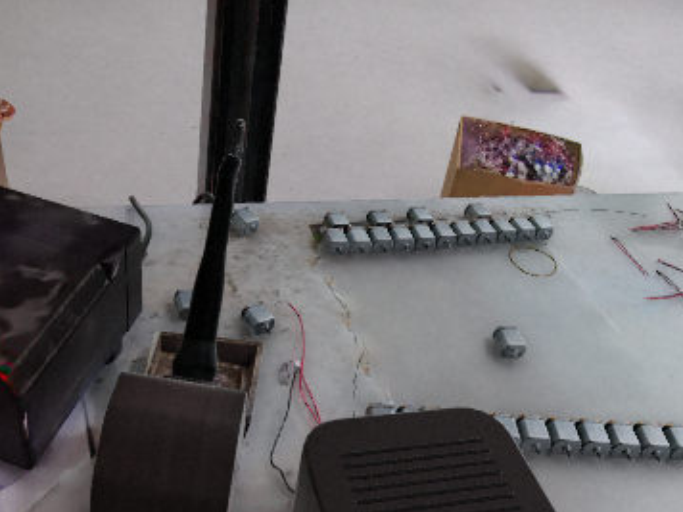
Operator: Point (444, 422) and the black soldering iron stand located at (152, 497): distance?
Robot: Approx. 15.8 centimeters
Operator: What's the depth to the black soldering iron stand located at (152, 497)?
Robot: Approx. 38.4 centimeters
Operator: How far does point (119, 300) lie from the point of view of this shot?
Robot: Approx. 50.5 centimeters
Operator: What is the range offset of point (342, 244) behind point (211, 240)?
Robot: Approx. 20.0 centimeters
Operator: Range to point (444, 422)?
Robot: Approx. 43.5 centimeters
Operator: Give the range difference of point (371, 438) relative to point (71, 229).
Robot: Approx. -7.4 centimeters
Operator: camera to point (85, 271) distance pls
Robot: Approx. 46.6 centimeters
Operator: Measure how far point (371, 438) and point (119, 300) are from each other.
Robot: Approx. 19.3 centimeters
